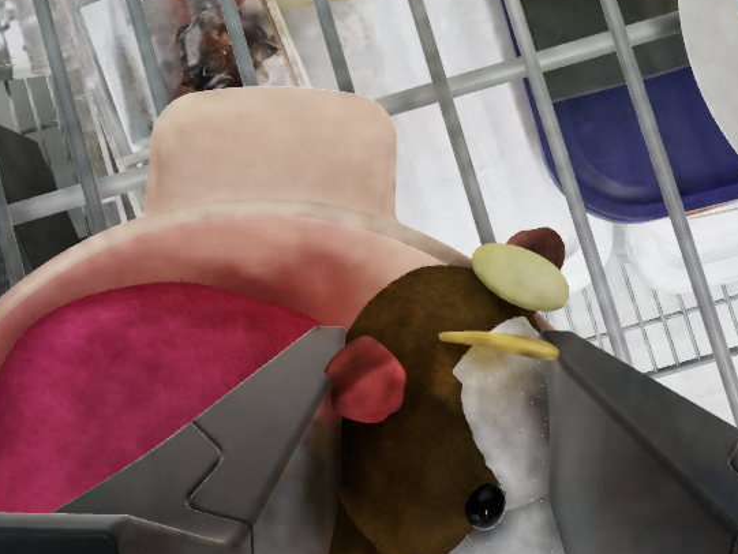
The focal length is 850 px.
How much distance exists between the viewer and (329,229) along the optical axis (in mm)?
139

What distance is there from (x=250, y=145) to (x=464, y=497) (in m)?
0.063

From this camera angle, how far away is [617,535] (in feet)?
0.269

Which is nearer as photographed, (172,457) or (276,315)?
(172,457)

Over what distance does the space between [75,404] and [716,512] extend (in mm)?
90

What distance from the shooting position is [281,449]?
0.073 metres

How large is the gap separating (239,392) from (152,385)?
45 millimetres

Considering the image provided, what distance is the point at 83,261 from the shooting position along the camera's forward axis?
0.427 ft

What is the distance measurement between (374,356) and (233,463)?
0.022 metres

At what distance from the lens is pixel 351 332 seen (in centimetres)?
10.6

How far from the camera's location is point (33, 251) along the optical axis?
665 millimetres

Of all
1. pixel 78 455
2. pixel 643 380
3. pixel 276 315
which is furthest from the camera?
pixel 276 315

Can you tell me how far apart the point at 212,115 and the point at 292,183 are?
0.017 m

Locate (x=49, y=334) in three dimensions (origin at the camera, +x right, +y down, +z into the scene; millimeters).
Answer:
(-48, 9, 127)

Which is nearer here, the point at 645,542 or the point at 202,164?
the point at 645,542

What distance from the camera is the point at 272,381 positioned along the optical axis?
8.9 centimetres

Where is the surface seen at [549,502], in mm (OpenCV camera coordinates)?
(22, 27, 102)

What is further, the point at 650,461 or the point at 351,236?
the point at 351,236

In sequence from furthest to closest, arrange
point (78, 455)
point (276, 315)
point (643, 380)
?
point (276, 315), point (78, 455), point (643, 380)

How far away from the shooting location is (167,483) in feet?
0.217

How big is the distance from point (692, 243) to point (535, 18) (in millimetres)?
399

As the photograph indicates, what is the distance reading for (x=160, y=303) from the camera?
5.35 inches

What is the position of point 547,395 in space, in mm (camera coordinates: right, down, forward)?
(22, 14, 103)
